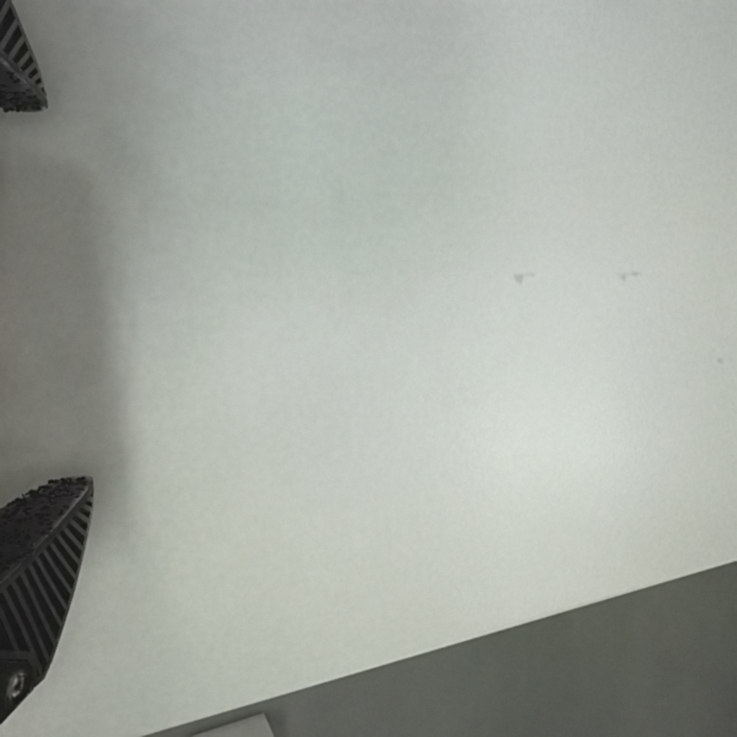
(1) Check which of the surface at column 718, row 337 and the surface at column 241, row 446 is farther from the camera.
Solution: The surface at column 718, row 337
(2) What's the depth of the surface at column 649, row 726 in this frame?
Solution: 1.415 meters
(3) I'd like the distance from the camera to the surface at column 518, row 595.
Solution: 0.249 meters
